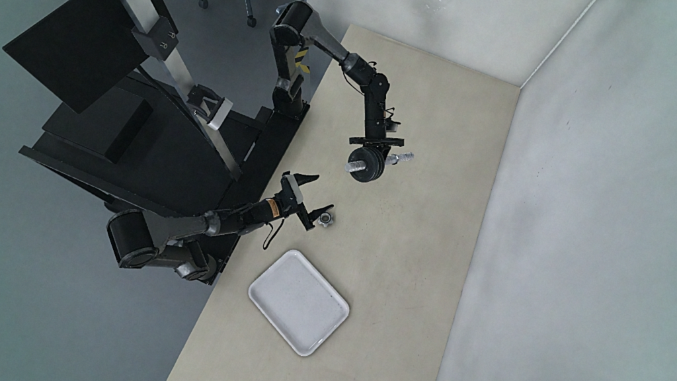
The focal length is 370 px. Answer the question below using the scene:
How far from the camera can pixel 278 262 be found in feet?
3.747

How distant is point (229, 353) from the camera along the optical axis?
106.2cm

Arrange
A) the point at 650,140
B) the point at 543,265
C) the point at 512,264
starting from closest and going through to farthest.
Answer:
the point at 650,140, the point at 543,265, the point at 512,264

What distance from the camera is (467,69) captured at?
1.429 m

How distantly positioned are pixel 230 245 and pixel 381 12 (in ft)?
3.227

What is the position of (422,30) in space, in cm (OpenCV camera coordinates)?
(30.6, -58.6, 136.7)

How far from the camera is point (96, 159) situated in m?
1.240

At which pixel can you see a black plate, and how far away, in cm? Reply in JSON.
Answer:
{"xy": [373, 163], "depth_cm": 96.8}

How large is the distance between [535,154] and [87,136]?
1344mm

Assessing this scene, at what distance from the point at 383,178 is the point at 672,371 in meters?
0.925

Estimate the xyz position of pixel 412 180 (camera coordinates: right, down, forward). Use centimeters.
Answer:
(24.9, -3.5, 126.4)

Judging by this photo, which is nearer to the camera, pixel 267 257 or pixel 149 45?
pixel 149 45

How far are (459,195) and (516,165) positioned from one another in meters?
0.205

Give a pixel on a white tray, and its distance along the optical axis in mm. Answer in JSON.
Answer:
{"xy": [288, 286], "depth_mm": 1126}

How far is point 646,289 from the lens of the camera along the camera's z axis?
463 mm

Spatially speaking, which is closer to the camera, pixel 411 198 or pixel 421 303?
pixel 421 303

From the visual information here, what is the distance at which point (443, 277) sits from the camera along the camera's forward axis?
115.6 centimetres

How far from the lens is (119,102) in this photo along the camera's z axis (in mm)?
1235

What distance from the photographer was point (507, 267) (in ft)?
2.942
